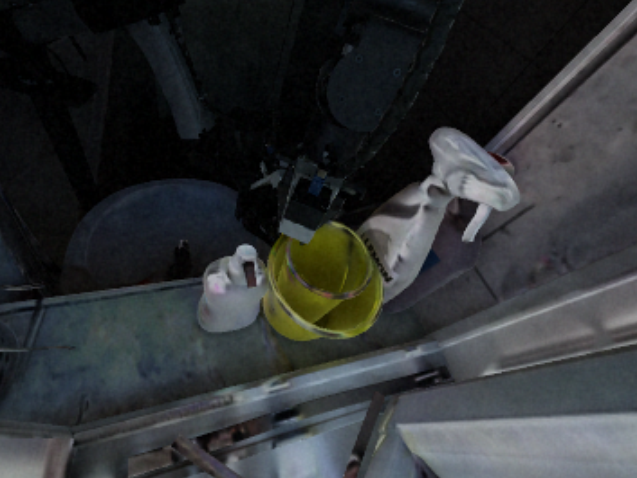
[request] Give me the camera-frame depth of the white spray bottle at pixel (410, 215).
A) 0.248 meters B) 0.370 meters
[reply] B
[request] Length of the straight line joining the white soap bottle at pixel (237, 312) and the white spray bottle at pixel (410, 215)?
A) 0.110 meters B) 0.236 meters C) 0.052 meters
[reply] B
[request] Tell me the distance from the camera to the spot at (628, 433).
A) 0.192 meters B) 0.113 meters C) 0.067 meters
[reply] A
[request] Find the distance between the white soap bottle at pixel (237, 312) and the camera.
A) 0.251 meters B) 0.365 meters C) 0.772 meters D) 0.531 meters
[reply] B
